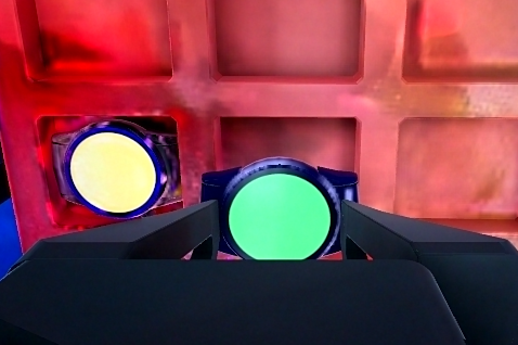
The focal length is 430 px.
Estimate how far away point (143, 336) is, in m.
0.060
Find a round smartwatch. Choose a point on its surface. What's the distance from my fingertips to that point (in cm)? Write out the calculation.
Where the fingertips would meet: at (279, 217), depth ≈ 15.1 cm
Round smartwatch: at (113, 157), depth ≈ 17.1 cm
Ahead = object depth - fingertip depth = 17.1 - 15.1 = 2.0 cm
Right of the fingertips ≈ -6.6 cm
Down from the fingertips ≈ -1.9 cm
Distance = √(ahead² + right² + down²) = √(2.0² + (-6.6)² + (-1.9)²) = 7.2 cm
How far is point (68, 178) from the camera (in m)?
0.175
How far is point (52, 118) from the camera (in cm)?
17.9
